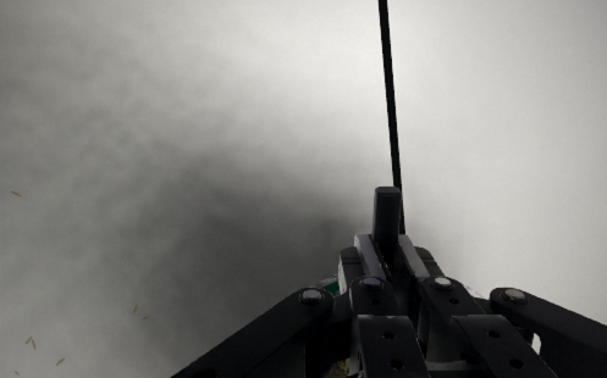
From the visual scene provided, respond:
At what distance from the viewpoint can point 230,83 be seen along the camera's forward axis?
25.7cm

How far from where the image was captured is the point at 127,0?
9.93 inches

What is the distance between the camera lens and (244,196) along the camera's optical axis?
263mm

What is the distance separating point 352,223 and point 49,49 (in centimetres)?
21.5

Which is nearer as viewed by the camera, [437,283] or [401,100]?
[437,283]

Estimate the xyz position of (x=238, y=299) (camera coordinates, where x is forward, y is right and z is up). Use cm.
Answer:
(26.9, -4.2, -7.2)

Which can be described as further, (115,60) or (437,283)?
(115,60)

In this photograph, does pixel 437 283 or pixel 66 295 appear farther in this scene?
pixel 66 295

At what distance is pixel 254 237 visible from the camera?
26.6 centimetres

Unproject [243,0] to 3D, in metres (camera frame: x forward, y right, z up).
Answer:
(0.253, -0.036, 0.114)

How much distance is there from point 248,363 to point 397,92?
207 mm

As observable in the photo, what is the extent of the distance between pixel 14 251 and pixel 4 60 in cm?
11.9

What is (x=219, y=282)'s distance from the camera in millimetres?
268

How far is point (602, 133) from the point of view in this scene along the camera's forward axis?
0.261 m

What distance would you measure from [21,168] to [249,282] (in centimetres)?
15.9

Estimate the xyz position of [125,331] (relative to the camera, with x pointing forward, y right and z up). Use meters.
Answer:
(0.271, -0.116, -0.093)

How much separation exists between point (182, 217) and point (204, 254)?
0.027 meters

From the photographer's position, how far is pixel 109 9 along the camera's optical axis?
0.829 ft

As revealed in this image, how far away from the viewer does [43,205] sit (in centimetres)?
26.3

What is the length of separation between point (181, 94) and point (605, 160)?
270 mm

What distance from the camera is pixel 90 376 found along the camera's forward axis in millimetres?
273
